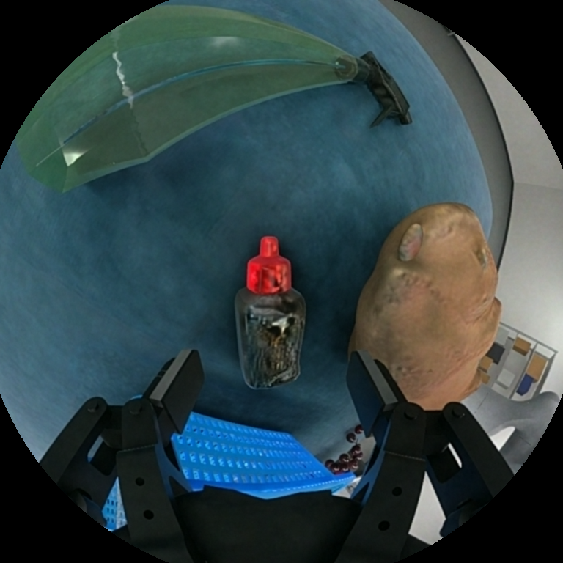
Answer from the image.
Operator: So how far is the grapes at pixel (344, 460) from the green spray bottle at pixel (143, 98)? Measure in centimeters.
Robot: Estimated: 45.5 centimetres.
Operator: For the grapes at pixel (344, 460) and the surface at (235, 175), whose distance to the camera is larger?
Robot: The grapes at pixel (344, 460) lies farther out.
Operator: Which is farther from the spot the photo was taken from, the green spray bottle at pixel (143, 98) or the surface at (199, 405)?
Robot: The more distant is the surface at (199, 405).
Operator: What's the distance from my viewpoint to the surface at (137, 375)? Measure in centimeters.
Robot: It's about 13.8 centimetres away.
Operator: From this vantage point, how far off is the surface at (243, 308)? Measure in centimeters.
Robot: It's 12.6 centimetres away.
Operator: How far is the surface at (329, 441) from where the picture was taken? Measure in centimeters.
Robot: Approximately 28.4 centimetres.
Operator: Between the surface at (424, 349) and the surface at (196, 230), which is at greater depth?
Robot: I'd go with the surface at (196, 230).
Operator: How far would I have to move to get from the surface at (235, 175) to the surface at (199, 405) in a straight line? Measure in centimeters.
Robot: approx 20.4 centimetres
